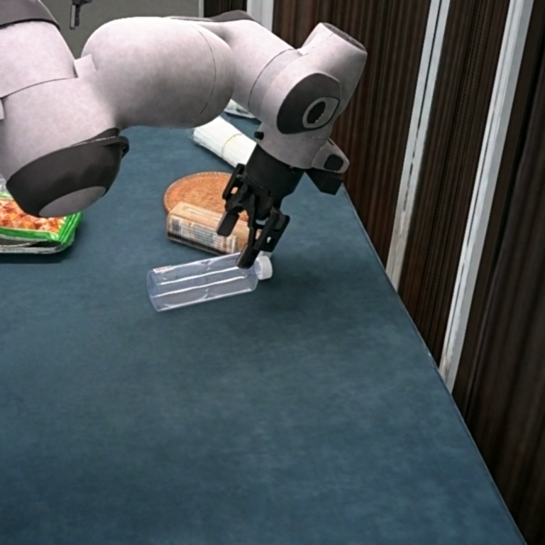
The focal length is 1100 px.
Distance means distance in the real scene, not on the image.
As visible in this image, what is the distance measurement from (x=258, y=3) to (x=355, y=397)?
3.361ft

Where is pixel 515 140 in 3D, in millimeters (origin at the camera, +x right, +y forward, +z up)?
(276, 1251, 150)

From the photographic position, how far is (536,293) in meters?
1.323

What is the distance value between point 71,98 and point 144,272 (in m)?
0.612

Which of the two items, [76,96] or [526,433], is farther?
[526,433]

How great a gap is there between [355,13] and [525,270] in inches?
30.27

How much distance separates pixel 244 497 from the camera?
128.8 centimetres

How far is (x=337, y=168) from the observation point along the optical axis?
1.484 meters

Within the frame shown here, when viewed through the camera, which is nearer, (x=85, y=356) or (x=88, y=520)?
(x=88, y=520)

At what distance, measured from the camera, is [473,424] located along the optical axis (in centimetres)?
152.3

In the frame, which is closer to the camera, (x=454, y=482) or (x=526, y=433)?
(x=454, y=482)

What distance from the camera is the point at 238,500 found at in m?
1.284

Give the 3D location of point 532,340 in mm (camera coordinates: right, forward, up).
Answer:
(320, 1355, -84)

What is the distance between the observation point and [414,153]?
6.117 ft

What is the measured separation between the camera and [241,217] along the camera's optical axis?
1712 millimetres

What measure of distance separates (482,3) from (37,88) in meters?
0.678

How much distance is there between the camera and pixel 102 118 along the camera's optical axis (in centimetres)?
103.0

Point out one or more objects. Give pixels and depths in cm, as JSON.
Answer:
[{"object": "clear bottle", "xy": [197, 277], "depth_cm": 152.5}]
